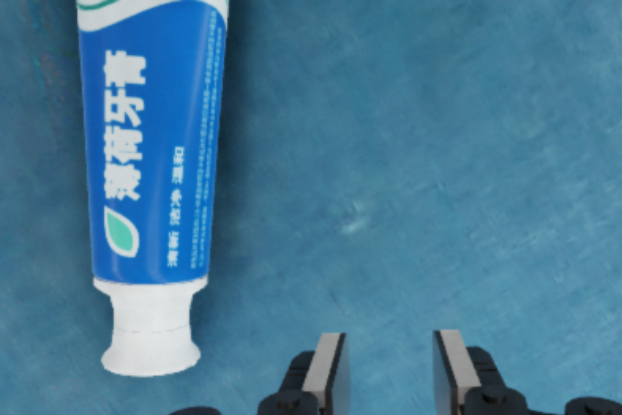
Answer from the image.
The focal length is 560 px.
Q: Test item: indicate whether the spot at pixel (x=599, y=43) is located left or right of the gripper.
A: right
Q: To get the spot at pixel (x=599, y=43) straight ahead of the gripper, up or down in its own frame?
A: up
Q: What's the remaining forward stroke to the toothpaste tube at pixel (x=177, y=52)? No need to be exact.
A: 4 centimeters
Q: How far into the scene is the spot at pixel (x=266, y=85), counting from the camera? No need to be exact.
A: 20 centimeters
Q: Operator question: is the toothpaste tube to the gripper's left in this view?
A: yep
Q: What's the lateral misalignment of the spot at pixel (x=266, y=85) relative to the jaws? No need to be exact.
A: 4 centimeters left
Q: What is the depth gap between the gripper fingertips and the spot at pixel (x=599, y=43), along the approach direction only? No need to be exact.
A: 7 centimeters
